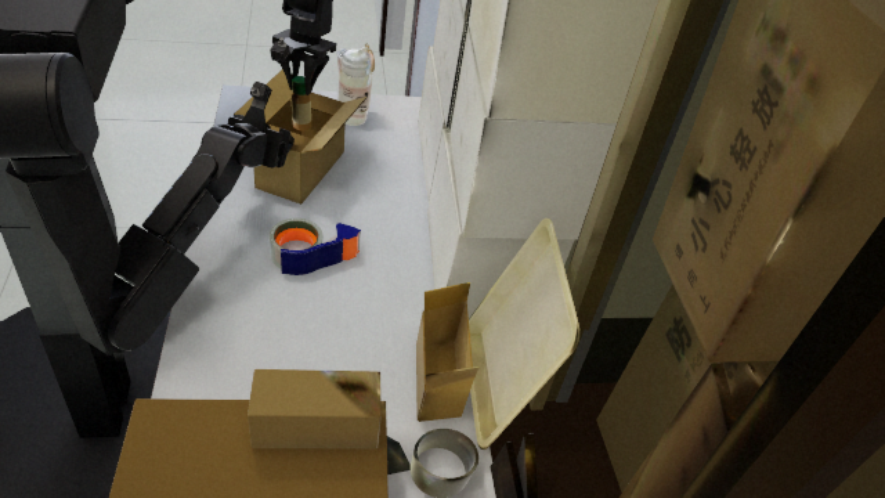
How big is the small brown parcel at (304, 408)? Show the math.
True span ≈ 16.0 cm
Edges: (248, 408), (381, 409)
Apparent span = √((381 - 248)² + (409 - 408)²) = 133 px
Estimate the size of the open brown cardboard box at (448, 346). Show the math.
True span ≈ 20.5 cm
Edges: (448, 286), (448, 419)
Apparent span = 419 - 286 = 133 px
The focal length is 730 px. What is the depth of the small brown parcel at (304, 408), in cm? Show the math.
Distance = focal length × true span / apparent span = 730 × 16.0 / 133 = 87.8 cm
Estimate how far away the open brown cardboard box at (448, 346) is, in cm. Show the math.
Distance = focal length × true span / apparent span = 730 × 20.5 / 133 = 112.5 cm
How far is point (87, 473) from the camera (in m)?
1.525
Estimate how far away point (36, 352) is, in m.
1.718
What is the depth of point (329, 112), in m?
1.472
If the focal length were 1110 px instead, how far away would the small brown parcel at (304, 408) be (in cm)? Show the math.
Distance = focal length × true span / apparent span = 1110 × 16.0 / 133 = 133.5 cm
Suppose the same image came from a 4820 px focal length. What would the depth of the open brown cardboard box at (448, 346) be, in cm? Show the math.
Distance = focal length × true span / apparent span = 4820 × 20.5 / 133 = 742.9 cm
